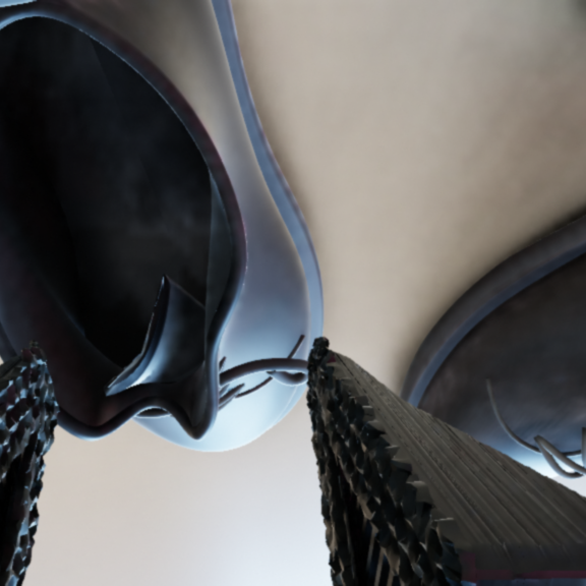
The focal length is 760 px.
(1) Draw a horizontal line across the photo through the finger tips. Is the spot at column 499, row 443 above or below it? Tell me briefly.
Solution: In the photo, the spot at column 499, row 443 is below the finger tips.
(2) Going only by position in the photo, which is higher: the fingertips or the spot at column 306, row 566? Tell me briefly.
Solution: In the photo, the fingertips appear higher than the spot at column 306, row 566.
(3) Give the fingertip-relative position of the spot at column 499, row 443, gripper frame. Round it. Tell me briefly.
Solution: It's 13 cm to the right, 13 cm down and 12 cm forward.
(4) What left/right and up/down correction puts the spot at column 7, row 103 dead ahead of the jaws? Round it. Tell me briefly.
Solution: Shift it 6 cm to the left and 2 cm up.
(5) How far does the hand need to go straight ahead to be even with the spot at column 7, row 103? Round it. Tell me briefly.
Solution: It's 12 cm.
